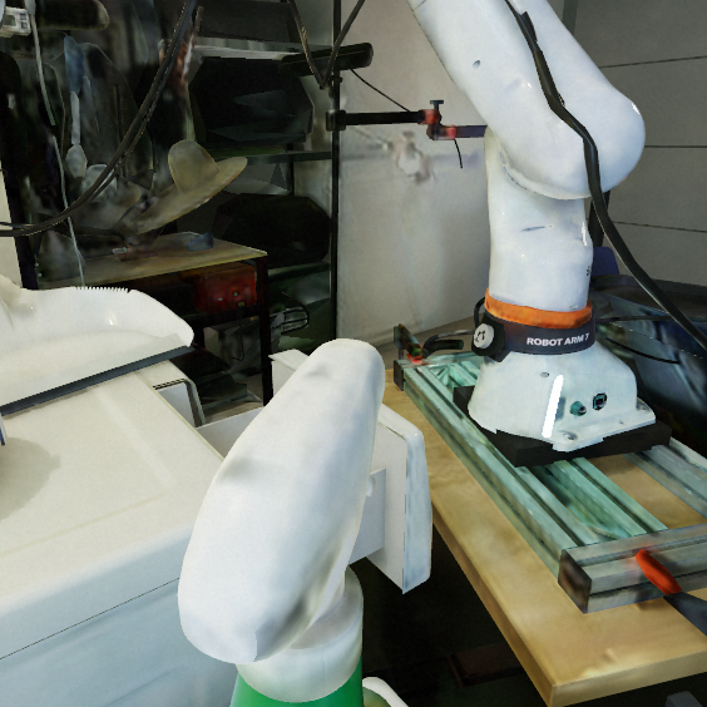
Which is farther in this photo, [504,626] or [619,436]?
[619,436]

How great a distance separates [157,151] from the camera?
1710 millimetres

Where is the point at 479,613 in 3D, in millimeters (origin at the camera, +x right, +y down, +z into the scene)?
(339, 710, 1632)

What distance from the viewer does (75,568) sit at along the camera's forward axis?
0.325m

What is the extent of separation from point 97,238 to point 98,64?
44.1 centimetres

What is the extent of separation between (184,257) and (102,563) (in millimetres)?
1231

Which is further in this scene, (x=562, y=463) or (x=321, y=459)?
(x=562, y=463)

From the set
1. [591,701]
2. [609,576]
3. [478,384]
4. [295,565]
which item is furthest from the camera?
[591,701]

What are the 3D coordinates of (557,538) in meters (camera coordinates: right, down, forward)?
(0.193, 0.177, 0.577)

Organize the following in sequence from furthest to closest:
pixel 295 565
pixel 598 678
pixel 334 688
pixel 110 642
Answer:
pixel 598 678 → pixel 110 642 → pixel 334 688 → pixel 295 565

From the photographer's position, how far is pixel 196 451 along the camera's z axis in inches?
17.48

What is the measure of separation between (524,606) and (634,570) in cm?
10.1

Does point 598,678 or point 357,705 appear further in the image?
point 598,678

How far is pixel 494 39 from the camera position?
55.0 centimetres

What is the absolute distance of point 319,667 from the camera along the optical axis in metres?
0.131

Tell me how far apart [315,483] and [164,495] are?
0.315 metres

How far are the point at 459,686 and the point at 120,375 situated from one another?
1.147m

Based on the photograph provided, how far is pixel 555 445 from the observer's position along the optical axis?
0.686 metres

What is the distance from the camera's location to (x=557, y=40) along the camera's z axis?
1.804 ft

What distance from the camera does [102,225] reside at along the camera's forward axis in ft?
4.553

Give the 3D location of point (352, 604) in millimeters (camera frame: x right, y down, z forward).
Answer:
(-1, 59, 138)

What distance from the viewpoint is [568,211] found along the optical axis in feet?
2.219

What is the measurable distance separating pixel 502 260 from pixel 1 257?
812 mm
